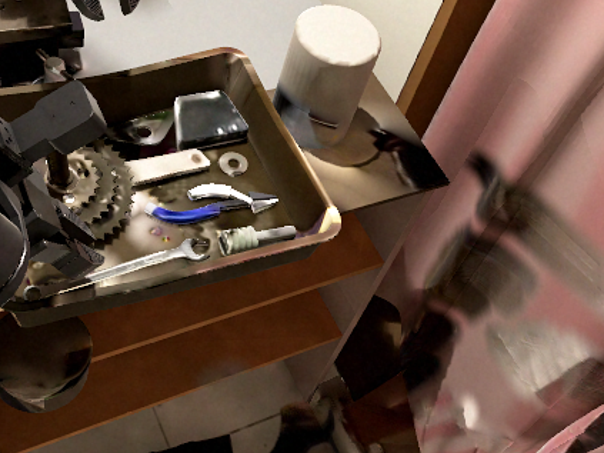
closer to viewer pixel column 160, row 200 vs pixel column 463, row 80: Pixel column 160, row 200
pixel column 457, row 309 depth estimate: 1380 millimeters
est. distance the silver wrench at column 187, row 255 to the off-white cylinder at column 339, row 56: 296 millimeters
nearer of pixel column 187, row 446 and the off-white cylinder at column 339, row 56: The off-white cylinder at column 339, row 56
